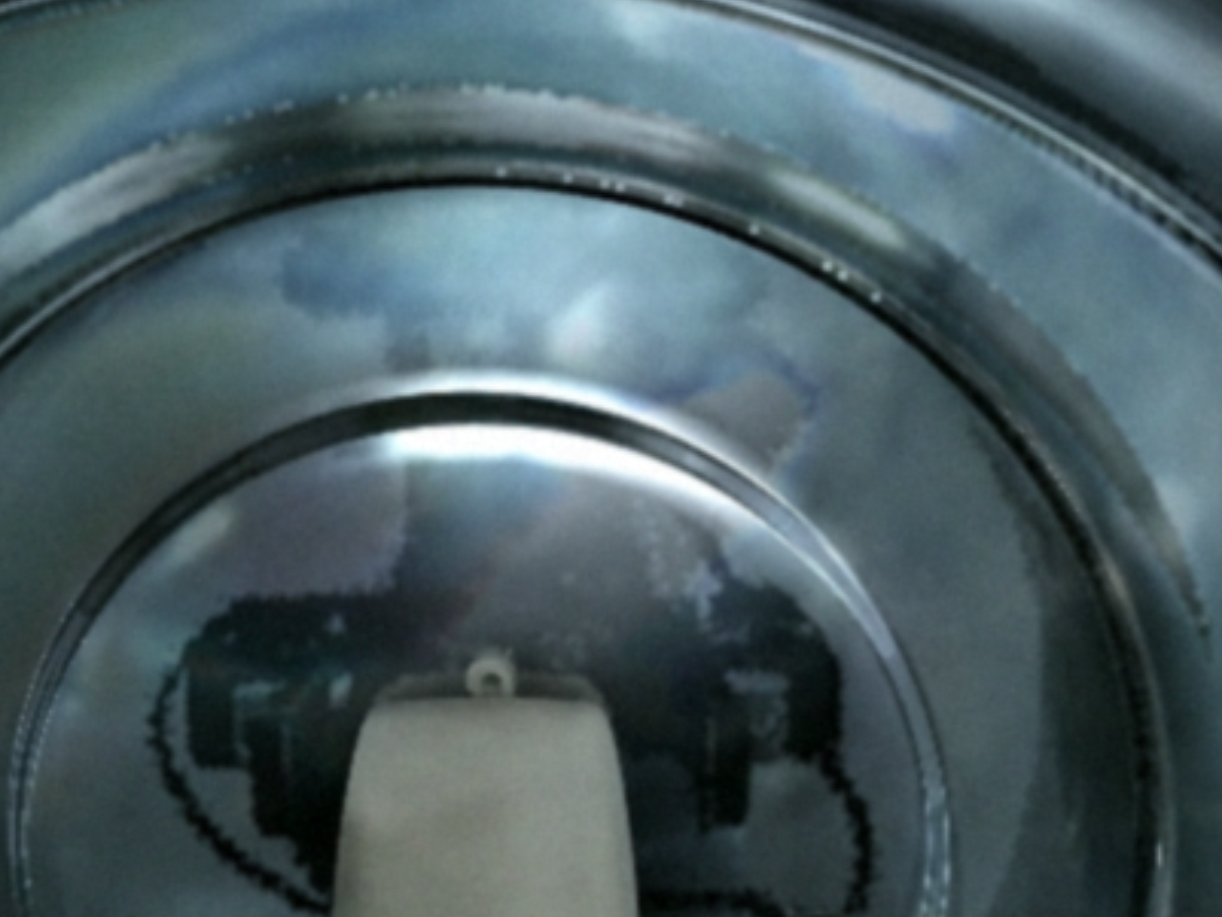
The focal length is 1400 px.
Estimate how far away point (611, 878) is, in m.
0.16
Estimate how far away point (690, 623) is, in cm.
18.8
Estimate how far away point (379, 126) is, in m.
0.17
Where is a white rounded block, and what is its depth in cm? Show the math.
Pixel: (483, 903)
Endpoints: (332, 915), (636, 915)
Apparent size = 636 - 332 = 304 px
Physical size ≈ 3.5 cm
Distance from the camera = focal length × physical size / apparent size = 1400 × 3.5 / 304 = 16.1 cm
